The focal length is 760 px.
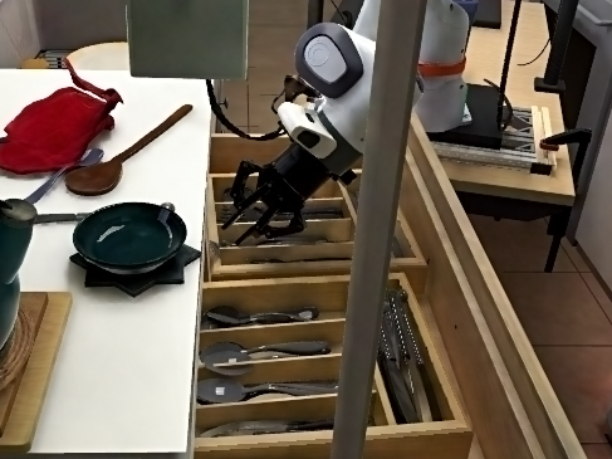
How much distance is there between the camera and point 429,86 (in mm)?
1494

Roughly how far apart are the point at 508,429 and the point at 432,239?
36.1cm

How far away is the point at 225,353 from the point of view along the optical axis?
0.976 metres

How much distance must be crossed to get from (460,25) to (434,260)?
0.533 m

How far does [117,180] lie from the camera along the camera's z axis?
0.994 metres

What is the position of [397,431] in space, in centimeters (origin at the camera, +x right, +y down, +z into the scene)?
(10.1, 22.3, 85.4)

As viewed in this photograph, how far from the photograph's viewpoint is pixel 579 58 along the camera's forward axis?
2.481 meters

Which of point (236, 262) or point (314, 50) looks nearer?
point (314, 50)

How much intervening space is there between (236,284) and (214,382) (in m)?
0.166

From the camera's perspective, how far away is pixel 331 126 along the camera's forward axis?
102.7 centimetres

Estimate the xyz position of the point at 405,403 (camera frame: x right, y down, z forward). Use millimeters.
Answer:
(116, 204, 912)

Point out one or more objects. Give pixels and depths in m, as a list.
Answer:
- dark green dish (143, 249): 0.856 m
- red towel (67, 131): 1.049 m
- wooden utensil (104, 172): 1.010 m

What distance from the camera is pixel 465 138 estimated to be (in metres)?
1.541

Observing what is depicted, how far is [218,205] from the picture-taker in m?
1.275

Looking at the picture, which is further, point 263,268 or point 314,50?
point 263,268

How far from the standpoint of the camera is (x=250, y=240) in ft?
4.079

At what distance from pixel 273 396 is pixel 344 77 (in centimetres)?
42.4

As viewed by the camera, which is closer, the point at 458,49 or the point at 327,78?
the point at 327,78
